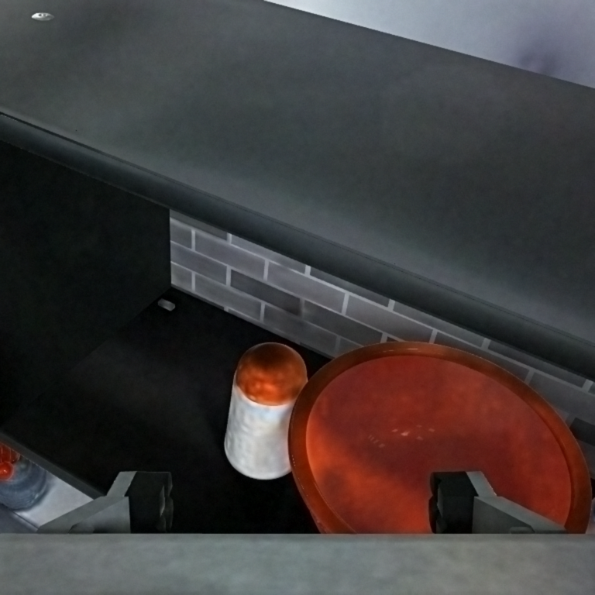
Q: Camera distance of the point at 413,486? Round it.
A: about 11 inches
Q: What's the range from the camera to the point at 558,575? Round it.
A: about 5 inches
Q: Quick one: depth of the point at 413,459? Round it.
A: about 11 inches
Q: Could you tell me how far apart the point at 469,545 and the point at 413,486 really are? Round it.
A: about 6 inches
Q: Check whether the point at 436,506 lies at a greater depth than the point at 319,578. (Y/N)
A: Y
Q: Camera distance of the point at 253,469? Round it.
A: about 11 inches
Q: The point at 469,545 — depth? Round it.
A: about 5 inches
